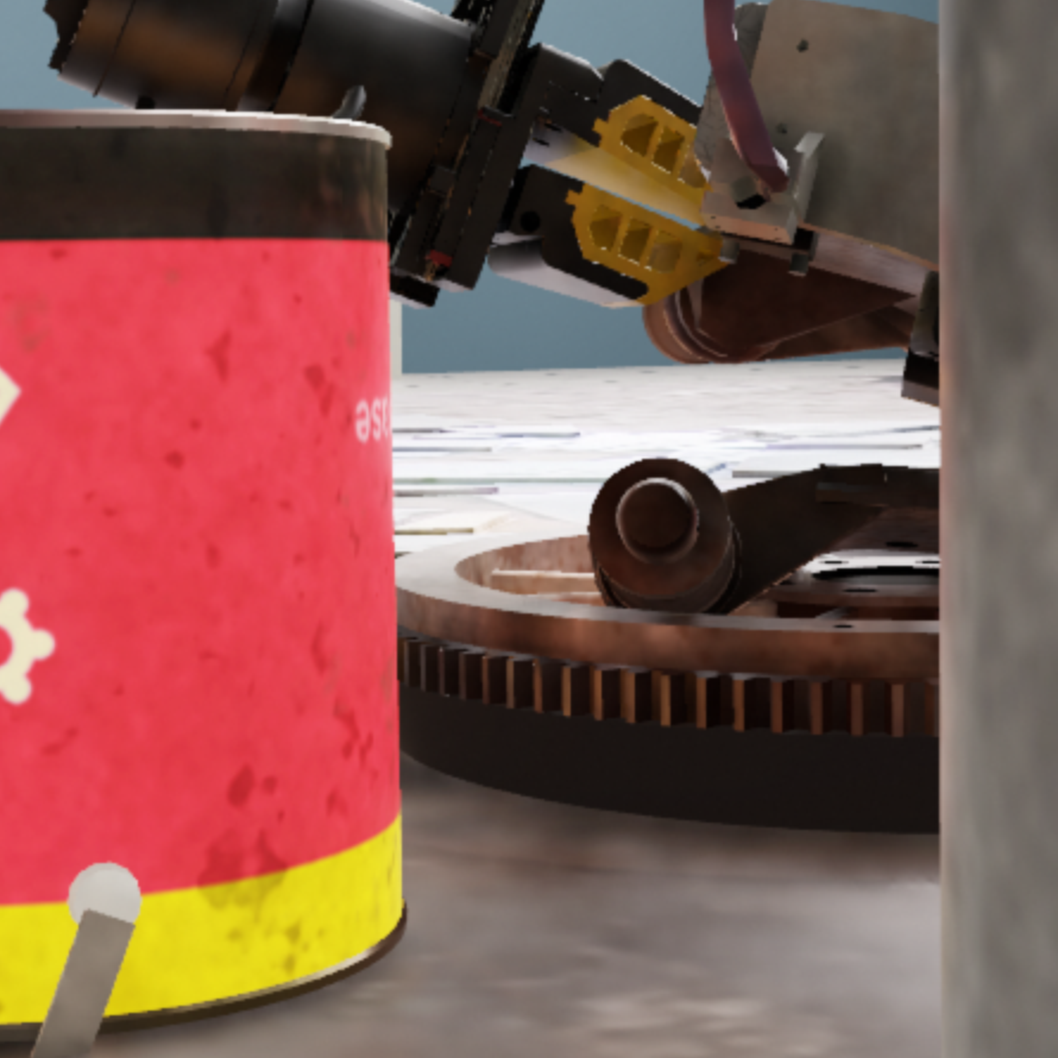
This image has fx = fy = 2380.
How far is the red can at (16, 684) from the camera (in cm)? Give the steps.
True size ≈ 16.1 cm
Endpoints: (4, 109), (25, 1041)
Size in pixels = √((25 − 4)² + (1041 − 109)²) = 932 px
Distance from the camera = focal length × true size / size in pixels = 2380 × 16.1 / 932 = 41.1 cm
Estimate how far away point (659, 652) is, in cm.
57.9
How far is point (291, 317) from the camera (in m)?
0.432
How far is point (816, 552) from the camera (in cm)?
61.8
